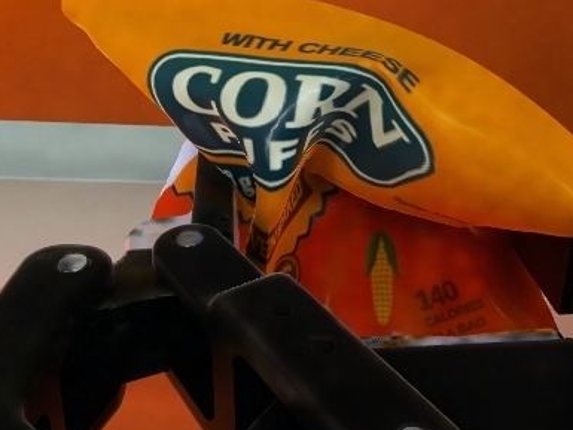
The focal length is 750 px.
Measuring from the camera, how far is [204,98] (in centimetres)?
13.3

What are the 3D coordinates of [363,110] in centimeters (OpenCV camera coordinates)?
(1.4, -1.9, 13.3)

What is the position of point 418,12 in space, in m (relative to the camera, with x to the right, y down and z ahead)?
(0.111, -0.170, 0.617)

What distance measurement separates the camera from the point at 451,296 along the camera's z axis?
159 millimetres

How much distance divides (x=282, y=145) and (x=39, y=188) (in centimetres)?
16.2

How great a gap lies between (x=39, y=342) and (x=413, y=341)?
0.05 m

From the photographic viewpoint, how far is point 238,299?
9.8 cm

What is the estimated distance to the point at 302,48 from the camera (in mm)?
130

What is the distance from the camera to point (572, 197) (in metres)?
0.12

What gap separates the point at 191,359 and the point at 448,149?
5.6 centimetres

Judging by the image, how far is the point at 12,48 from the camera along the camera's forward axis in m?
0.54

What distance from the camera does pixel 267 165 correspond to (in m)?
0.13

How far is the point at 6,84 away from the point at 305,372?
0.49 meters

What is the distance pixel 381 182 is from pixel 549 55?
1.720 feet

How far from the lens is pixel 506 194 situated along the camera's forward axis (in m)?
0.13

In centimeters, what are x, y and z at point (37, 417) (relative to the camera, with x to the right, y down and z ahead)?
(-3.1, 2.5, 9.5)

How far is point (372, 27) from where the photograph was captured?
135 millimetres
